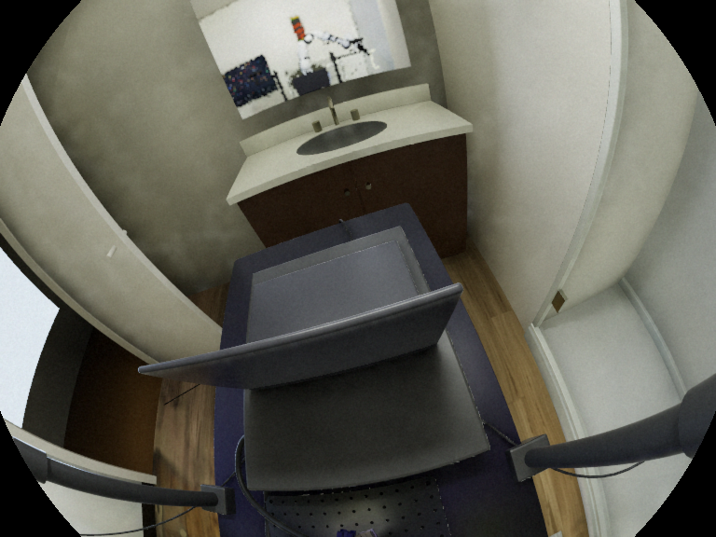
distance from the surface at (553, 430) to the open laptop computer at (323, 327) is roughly 1251 mm
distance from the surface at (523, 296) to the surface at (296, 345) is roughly 1209 mm
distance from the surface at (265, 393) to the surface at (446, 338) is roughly 318 mm
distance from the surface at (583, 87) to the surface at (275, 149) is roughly 1284 mm
